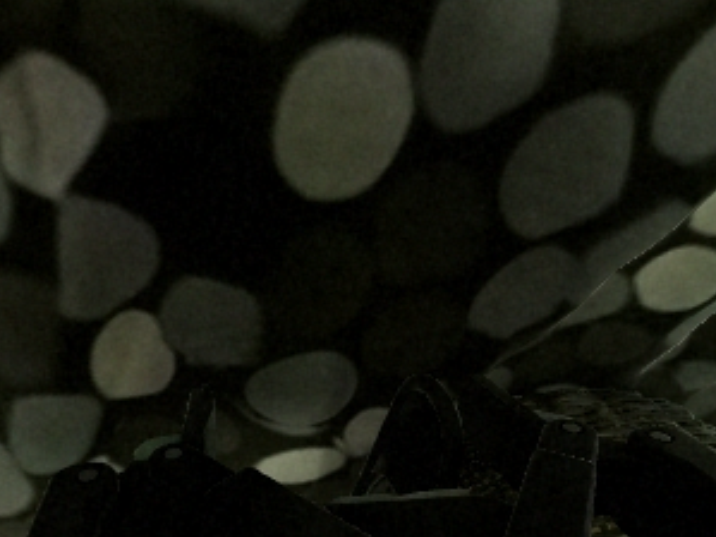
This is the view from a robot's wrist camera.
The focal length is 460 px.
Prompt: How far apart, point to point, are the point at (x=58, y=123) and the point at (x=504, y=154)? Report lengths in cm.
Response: Around 14.1cm.

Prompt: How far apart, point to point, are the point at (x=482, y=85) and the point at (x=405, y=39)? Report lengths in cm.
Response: Around 3.1cm.

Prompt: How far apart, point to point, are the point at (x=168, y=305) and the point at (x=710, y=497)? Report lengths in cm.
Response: Around 16.7cm.

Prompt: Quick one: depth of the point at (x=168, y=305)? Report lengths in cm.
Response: 17.5cm.

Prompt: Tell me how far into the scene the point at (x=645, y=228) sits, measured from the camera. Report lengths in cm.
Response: Approximately 18.1cm.

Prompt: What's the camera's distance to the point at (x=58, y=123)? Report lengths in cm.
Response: I'd say 13.8cm.

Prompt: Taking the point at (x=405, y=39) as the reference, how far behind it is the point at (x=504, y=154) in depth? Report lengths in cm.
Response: That's about 3.1cm.

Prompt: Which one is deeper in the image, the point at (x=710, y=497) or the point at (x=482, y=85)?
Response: The point at (x=482, y=85), by depth.

